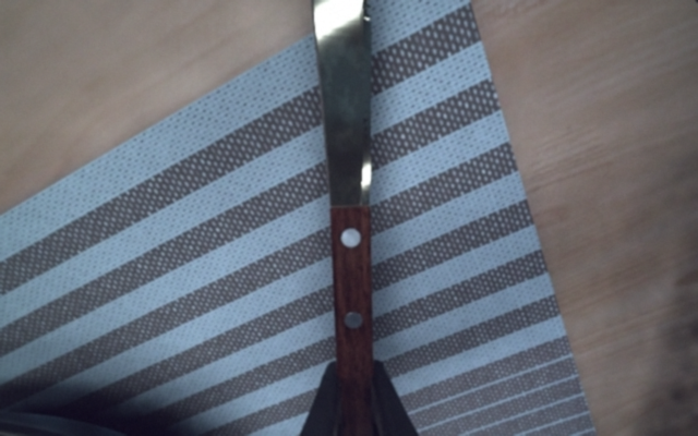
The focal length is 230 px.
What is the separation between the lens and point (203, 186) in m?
0.083

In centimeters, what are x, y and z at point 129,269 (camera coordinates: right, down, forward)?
(-8.8, 2.1, 9.1)

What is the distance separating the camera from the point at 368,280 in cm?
6.9

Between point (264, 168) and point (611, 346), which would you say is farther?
point (611, 346)

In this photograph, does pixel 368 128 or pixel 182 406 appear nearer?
pixel 368 128

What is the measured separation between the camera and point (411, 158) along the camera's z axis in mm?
81

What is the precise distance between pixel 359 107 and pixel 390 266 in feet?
0.196

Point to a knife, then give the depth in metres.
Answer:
[352, 101], 0.061 metres

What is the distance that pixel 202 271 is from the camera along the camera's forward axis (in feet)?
0.301

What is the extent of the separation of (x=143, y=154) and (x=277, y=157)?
4.7 centimetres

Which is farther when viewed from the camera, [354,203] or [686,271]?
[686,271]

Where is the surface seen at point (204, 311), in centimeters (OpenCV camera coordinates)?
(-6.1, 4.0, 9.6)

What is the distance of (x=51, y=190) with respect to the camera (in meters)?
0.083

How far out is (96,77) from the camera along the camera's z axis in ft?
0.251

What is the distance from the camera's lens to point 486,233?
8.8 centimetres

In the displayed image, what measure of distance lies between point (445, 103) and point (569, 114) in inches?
1.79

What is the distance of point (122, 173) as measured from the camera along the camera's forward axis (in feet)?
0.269

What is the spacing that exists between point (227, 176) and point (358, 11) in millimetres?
64
